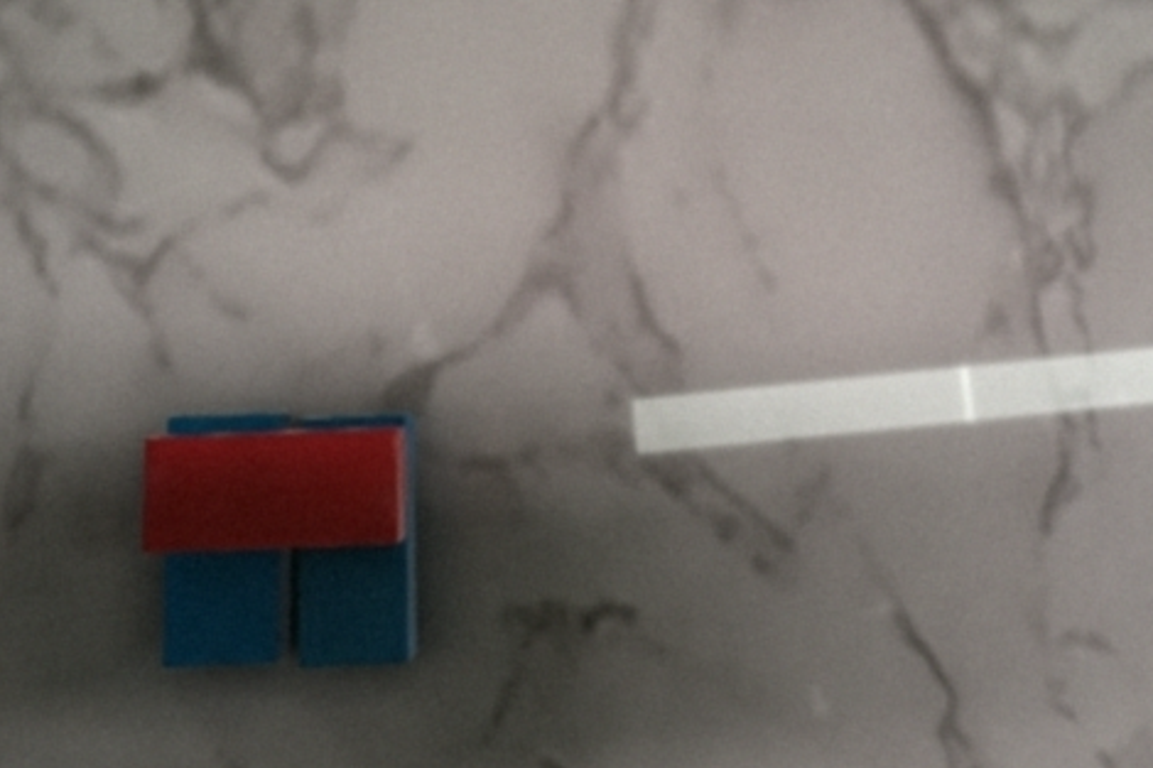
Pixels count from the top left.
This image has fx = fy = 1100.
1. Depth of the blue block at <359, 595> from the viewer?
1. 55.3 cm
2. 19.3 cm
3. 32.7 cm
2. 19.3 cm
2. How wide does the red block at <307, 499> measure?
1.9 cm
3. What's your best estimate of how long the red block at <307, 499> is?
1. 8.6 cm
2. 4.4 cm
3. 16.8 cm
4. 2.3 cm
2. 4.4 cm
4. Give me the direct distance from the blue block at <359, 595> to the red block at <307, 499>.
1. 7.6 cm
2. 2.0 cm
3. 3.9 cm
2. 2.0 cm
